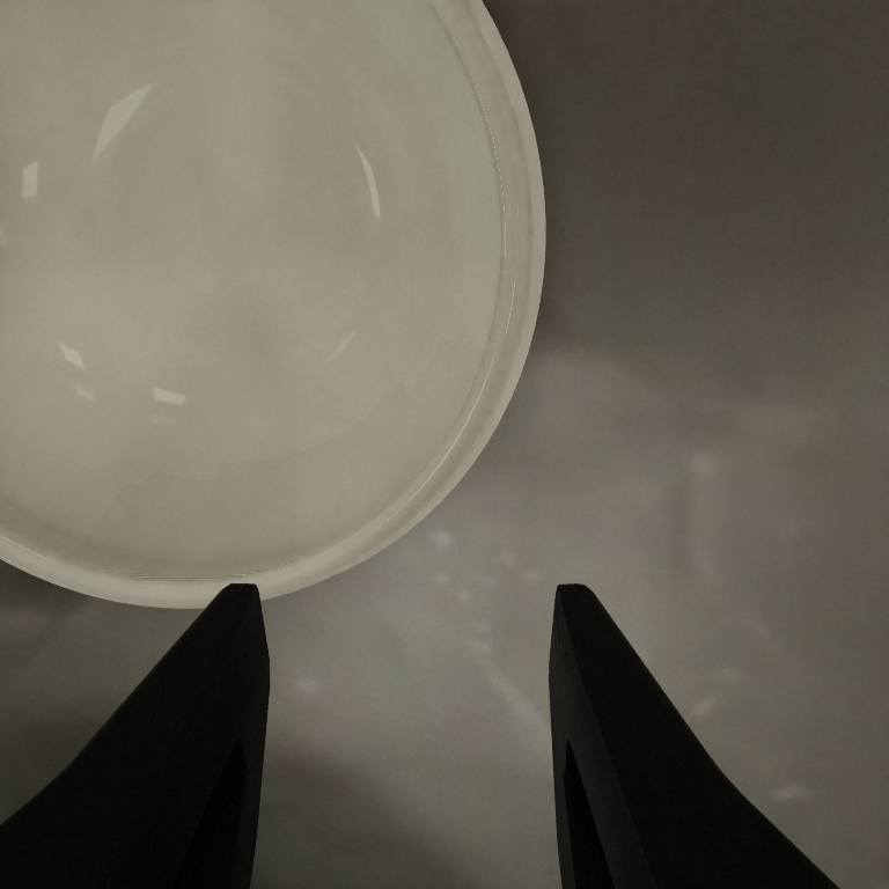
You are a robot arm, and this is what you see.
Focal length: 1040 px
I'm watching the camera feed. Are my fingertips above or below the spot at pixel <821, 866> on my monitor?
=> above
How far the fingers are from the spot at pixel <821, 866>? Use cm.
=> 16.3 centimetres
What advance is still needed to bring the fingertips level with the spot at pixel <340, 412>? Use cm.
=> 8.4 centimetres
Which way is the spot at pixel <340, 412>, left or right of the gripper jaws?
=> left
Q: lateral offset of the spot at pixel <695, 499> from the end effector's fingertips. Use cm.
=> right by 5.4 centimetres
